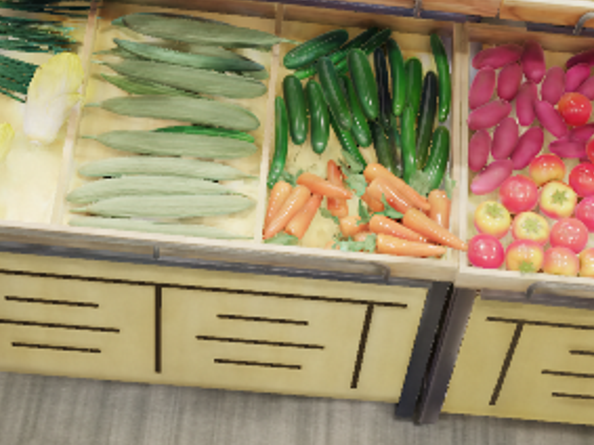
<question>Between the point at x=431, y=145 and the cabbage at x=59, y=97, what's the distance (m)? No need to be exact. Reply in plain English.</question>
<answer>The straight-line distance between the point at x=431, y=145 and the cabbage at x=59, y=97 is 0.8 m.</answer>
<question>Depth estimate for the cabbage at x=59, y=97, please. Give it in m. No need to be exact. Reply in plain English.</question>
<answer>The cabbage at x=59, y=97 is at a depth of 2.8 m.</answer>
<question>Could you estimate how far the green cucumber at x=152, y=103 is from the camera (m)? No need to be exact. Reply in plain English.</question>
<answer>Seen from the camera, the green cucumber at x=152, y=103 lies at a depth of 2.8 m.</answer>
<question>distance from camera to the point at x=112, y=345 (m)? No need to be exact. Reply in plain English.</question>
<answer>Looking through the camera, the point at x=112, y=345 is about 3.0 m away.</answer>
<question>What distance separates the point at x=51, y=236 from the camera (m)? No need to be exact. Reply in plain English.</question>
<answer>From the lens, the point at x=51, y=236 is about 2.7 m away.</answer>
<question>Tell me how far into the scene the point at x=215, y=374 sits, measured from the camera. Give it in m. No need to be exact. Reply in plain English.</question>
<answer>The camera is separated from the point at x=215, y=374 by 3.1 m.</answer>
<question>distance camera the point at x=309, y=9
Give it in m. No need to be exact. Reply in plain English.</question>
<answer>Judging by eye, the point at x=309, y=9 is 3.0 m from the camera.</answer>
